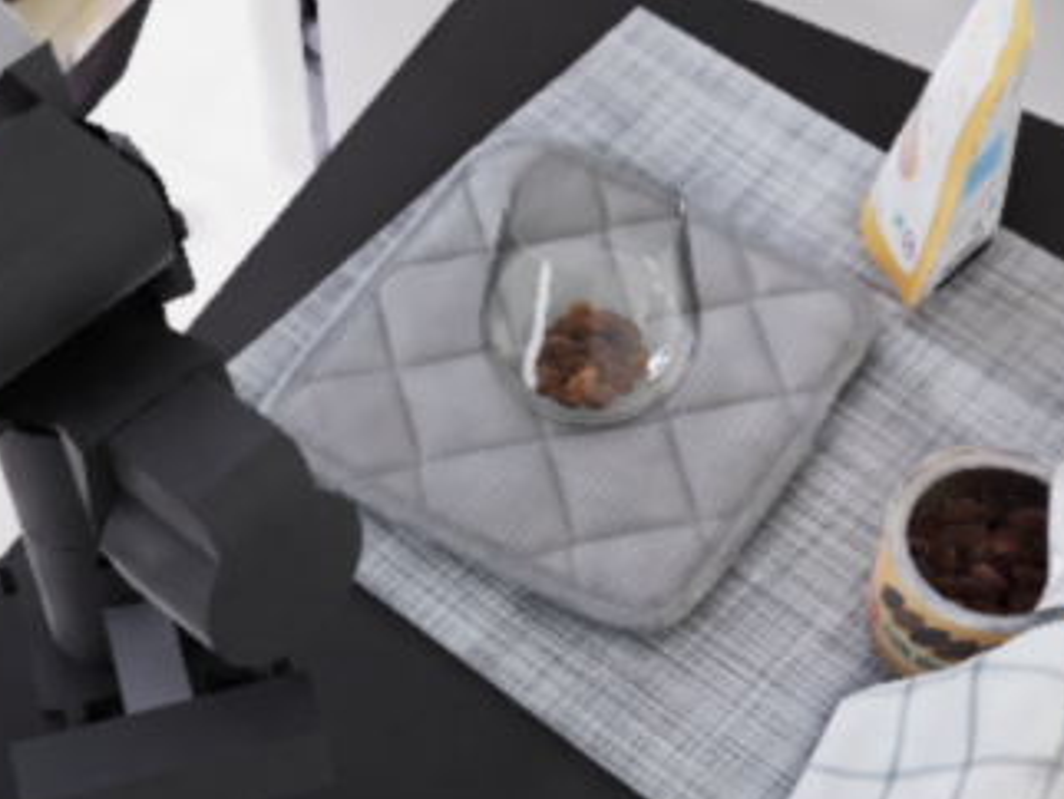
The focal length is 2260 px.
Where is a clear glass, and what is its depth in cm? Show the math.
Pixel: (563, 252)
Opposite edges: (589, 139), (589, 425)
Apparent size = 425 - 139 = 286 px
Actual size ≈ 11.3 cm
Distance from the camera = focal length * actual size / apparent size = 2260 * 11.3 / 286 = 89.3 cm
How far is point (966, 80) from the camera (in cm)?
90.2
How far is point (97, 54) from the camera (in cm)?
115.6
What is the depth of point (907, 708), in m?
0.867
